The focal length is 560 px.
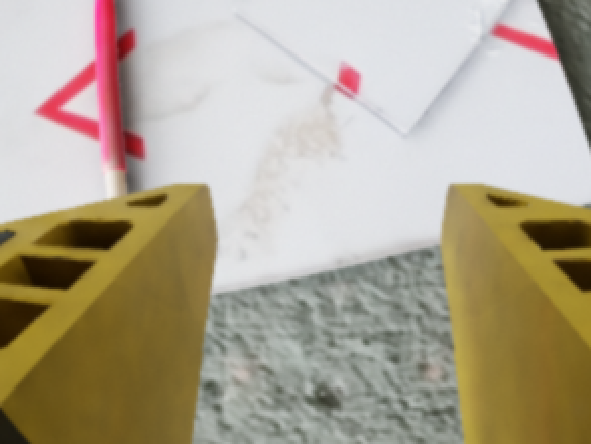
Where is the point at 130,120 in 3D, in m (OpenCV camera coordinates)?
(-0.069, -0.041, 0.221)

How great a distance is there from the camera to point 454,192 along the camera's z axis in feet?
0.282

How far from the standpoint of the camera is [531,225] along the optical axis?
0.069 m

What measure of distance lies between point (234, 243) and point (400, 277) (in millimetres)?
64

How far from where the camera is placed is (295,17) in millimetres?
218

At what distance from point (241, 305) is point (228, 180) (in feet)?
0.159

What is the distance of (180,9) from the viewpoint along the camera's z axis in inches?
8.89

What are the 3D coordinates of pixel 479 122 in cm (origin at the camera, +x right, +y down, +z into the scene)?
(7.3, -3.9, 21.0)

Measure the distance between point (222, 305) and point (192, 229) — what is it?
0.434ft

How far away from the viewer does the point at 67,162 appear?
0.220 m

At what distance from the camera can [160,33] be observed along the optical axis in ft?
0.738

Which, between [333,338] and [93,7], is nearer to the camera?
[333,338]

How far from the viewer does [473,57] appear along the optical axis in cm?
21.4

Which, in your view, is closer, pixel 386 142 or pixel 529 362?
pixel 529 362

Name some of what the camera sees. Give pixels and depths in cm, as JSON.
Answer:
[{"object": "red writing implement", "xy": [101, 67], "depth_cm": 21.4}, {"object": "small square panel", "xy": [396, 33], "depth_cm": 21.4}]

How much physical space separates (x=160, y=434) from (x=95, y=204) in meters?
0.034

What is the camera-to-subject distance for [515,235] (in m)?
0.065

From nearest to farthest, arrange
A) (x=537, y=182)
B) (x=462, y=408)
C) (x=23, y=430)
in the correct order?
(x=23, y=430) → (x=462, y=408) → (x=537, y=182)
